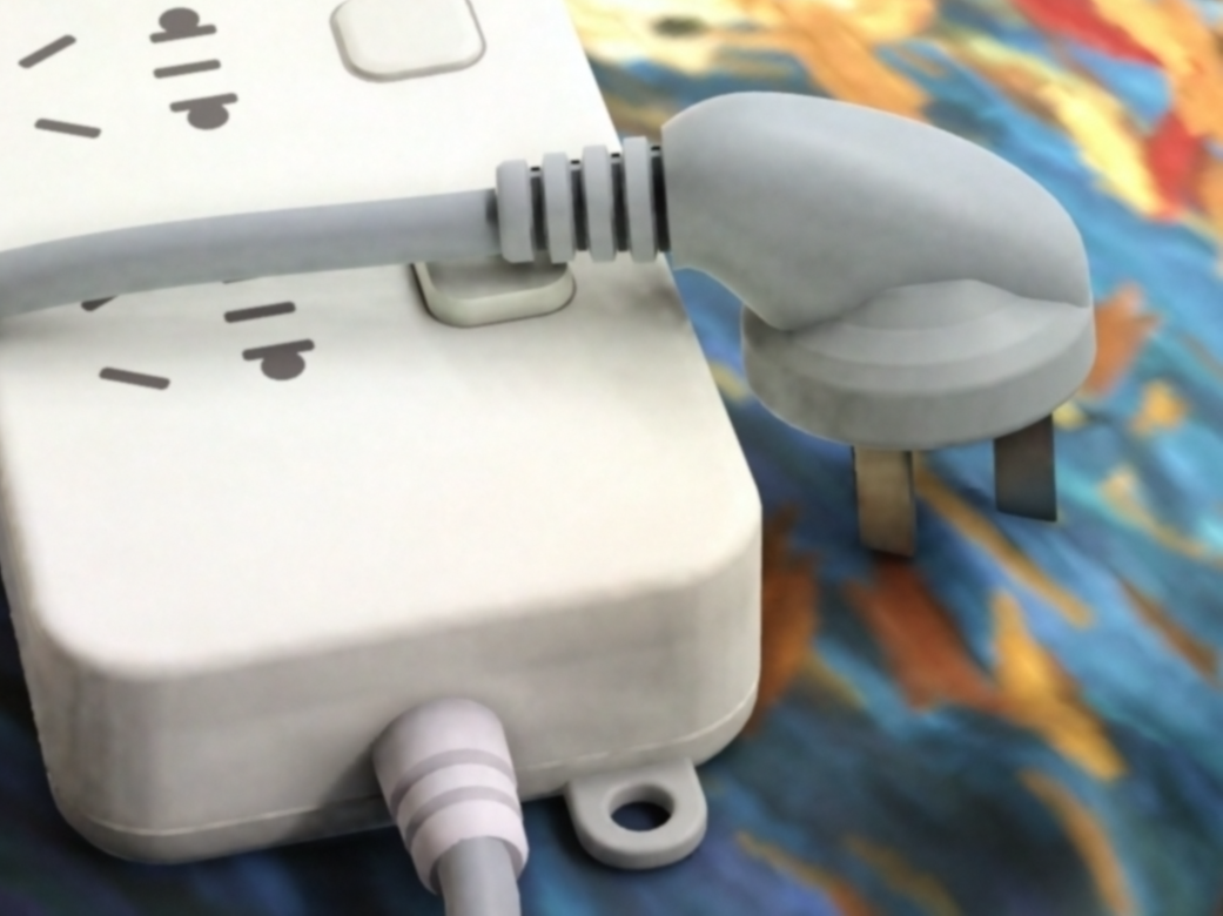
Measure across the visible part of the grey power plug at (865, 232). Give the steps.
Physical size: about 3.3 cm
Edge pixels: (746, 381), (946, 131)
Size in pixels = sqrt((946 - 746)^2 + (381 - 131)^2) = 320 px
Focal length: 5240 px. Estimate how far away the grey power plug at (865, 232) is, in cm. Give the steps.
Depth = focal length * physical size / size in pixels = 5240 * 3.3 / 320 = 54.0 cm
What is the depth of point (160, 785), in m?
0.507
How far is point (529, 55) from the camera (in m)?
0.567
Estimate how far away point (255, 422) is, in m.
0.523
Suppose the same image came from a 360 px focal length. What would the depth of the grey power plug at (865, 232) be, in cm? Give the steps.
Depth = focal length * physical size / size in pixels = 360 * 3.3 / 320 = 3.7 cm
